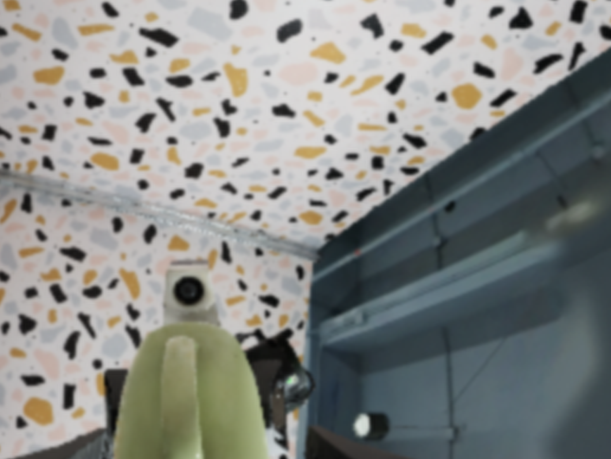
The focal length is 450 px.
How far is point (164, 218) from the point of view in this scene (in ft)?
3.288

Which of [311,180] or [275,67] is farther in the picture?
[311,180]

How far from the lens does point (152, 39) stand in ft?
1.977

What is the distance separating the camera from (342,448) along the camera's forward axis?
121mm

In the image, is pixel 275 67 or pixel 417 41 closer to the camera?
pixel 417 41

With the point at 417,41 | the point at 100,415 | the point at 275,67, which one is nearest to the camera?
the point at 417,41

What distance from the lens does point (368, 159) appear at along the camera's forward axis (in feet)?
2.945

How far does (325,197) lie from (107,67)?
55.3 cm

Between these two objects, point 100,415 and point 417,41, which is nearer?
point 417,41

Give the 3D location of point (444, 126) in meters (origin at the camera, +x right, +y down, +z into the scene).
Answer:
(0.263, -0.194, 0.803)

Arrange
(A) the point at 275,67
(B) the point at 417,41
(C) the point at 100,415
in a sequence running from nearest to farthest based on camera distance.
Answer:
1. (B) the point at 417,41
2. (A) the point at 275,67
3. (C) the point at 100,415

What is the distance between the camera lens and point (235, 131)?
0.808 m

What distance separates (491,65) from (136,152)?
2.208 ft

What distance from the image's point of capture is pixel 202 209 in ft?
3.415

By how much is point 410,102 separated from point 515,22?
0.237m

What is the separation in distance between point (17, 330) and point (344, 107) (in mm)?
765

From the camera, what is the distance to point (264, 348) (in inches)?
15.37

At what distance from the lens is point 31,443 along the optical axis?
0.676 meters

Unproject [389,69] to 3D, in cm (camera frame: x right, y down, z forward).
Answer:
(14.2, -25.5, 68.5)

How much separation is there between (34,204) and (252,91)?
0.558m

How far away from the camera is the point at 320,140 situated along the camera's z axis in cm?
84.3

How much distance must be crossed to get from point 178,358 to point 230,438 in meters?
0.046

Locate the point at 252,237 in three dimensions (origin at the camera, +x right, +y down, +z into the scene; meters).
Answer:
(-0.133, 0.021, 1.111)
